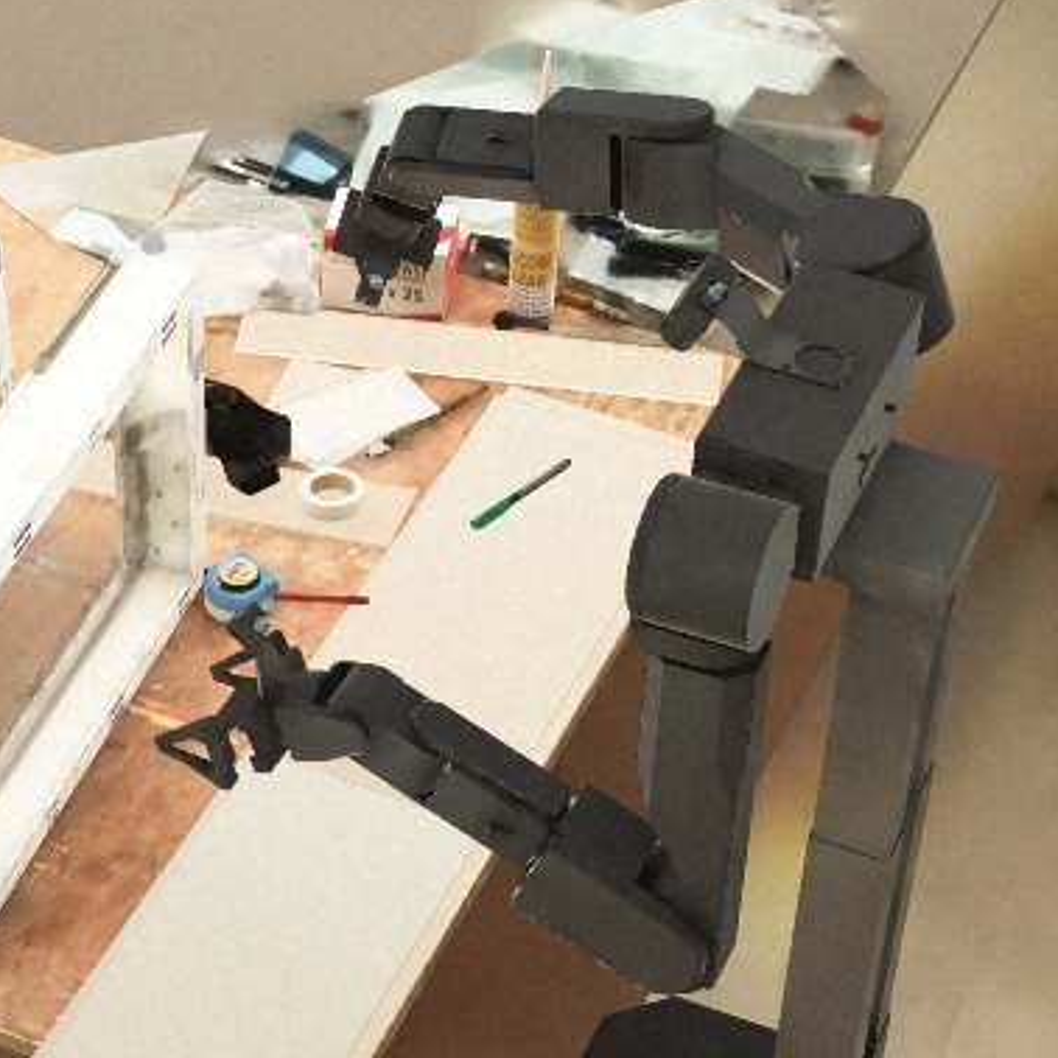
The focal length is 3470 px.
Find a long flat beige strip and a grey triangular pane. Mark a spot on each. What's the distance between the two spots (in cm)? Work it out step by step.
Long flat beige strip: pixel (443, 356), depth ≈ 357.0 cm
Grey triangular pane: pixel (102, 180), depth ≈ 375.5 cm
Gap across the image ≈ 43.0 cm
Depth gap = 375.5 − 357.0 = 18.5 cm
Distance = √(gap across the image² + depth gap²) = √(43.0² + 18.5²) = 46.8 cm
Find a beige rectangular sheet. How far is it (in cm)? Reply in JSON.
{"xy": [390, 505], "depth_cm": 338.8}
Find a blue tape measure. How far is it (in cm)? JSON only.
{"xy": [225, 591], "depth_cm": 323.1}
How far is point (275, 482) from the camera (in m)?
3.39
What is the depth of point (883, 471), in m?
2.91
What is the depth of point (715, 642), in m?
2.73
